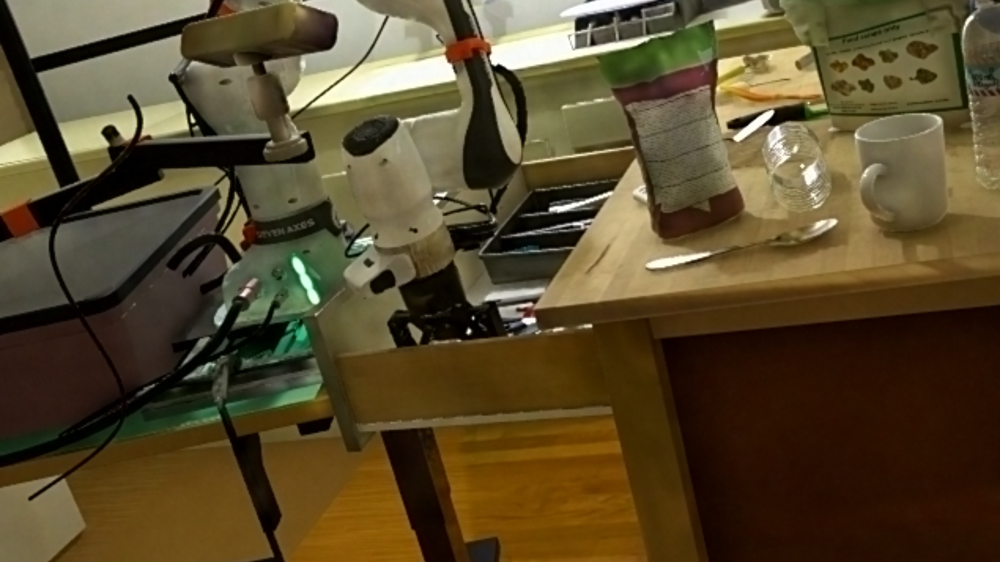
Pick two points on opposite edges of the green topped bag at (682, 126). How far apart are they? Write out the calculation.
True span ≈ 20.8 cm
Endpoints: (654, 37), (714, 225)
Apparent span = √((714 − 654)² + (225 − 37)²) = 197 px
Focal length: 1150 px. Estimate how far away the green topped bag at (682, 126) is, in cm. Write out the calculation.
Depth = focal length × true span / apparent span = 1150 × 20.8 / 197 = 121.4 cm
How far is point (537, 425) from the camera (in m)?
2.880
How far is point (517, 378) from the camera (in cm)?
134.2
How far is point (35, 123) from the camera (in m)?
1.874
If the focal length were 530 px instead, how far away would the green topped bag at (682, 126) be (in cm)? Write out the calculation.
Depth = focal length × true span / apparent span = 530 × 20.8 / 197 = 56.0 cm
